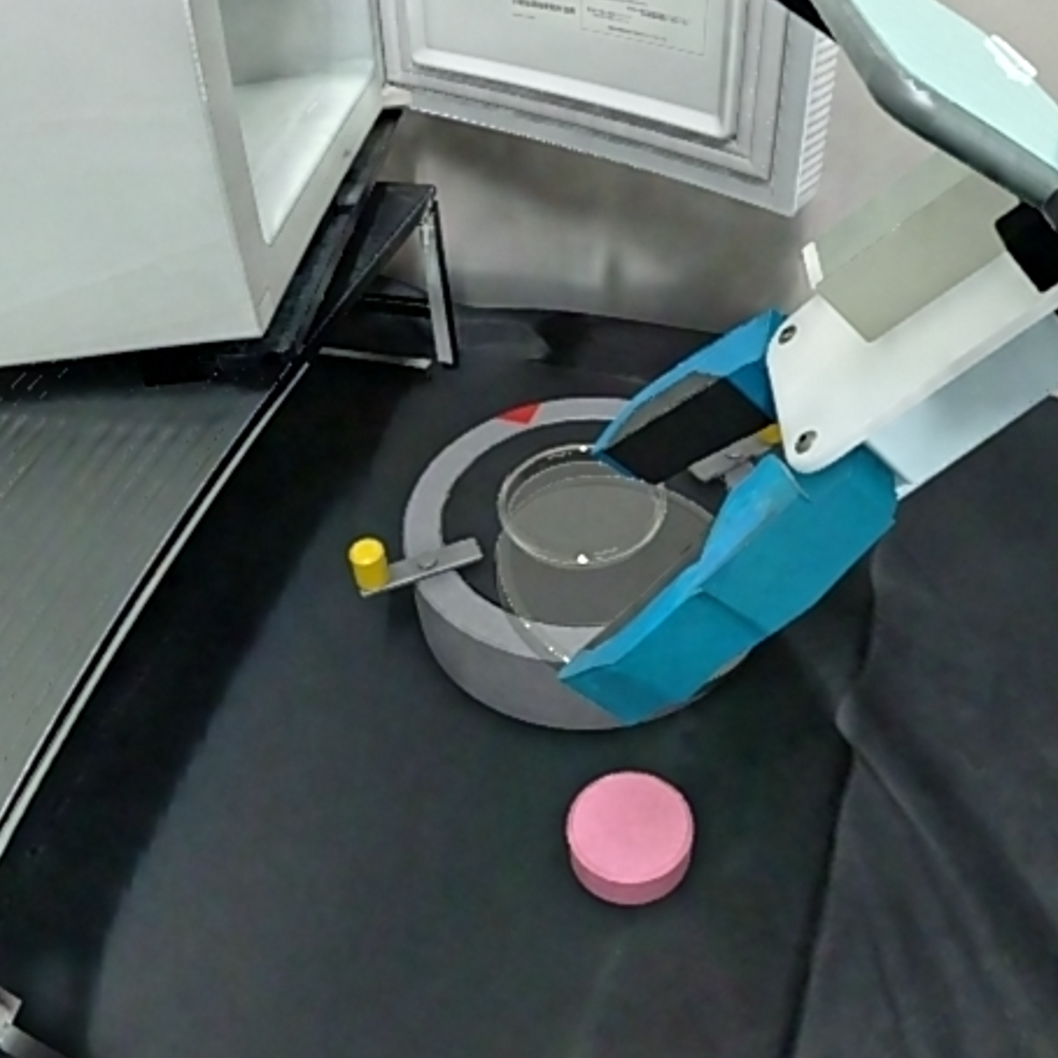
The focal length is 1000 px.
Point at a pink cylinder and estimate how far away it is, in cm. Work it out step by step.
Location: (639, 861)
Endpoints: (630, 774), (630, 904)
Span in the image = 904 − 774 = 130 px
Actual span ≈ 6.6 cm
Depth = focal length × actual span / span in the image = 1000 × 6.6 / 130 = 50.8 cm
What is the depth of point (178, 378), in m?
0.498
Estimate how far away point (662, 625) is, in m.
0.264
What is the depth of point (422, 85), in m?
0.623
